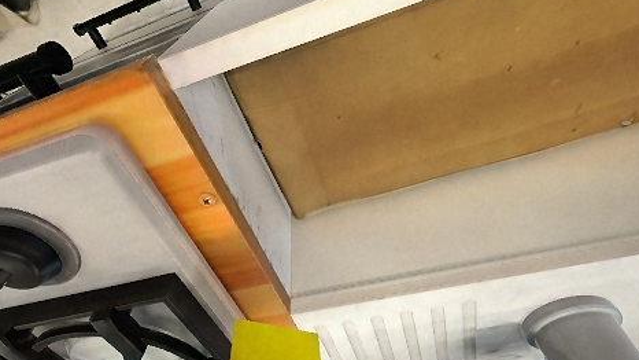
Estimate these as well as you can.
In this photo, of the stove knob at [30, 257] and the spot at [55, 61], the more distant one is the spot at [55, 61].
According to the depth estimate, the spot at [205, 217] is 15.3 cm from the camera.
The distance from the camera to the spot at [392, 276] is 21.1 cm.
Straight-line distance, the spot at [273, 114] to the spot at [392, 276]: 12.7 cm.
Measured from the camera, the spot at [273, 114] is 21.5 cm away.
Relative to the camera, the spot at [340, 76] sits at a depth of 20.9 cm.
